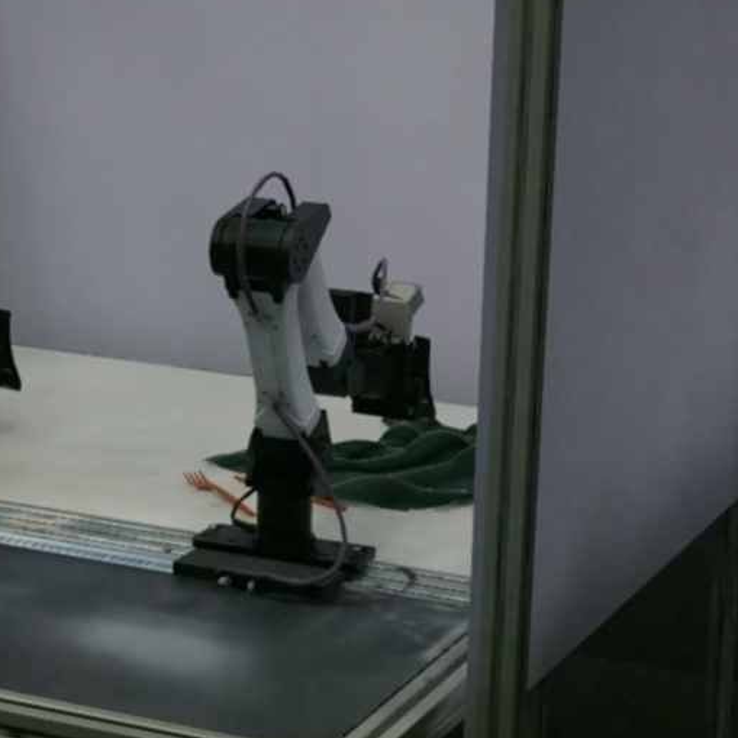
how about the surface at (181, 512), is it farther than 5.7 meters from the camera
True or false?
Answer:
false
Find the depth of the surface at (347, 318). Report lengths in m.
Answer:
2.94 meters
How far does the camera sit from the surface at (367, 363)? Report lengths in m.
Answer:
2.98 meters
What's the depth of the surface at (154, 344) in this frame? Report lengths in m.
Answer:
3.79 meters
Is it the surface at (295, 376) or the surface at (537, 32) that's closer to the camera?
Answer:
the surface at (537, 32)
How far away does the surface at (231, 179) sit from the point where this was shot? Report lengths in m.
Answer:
3.69 meters
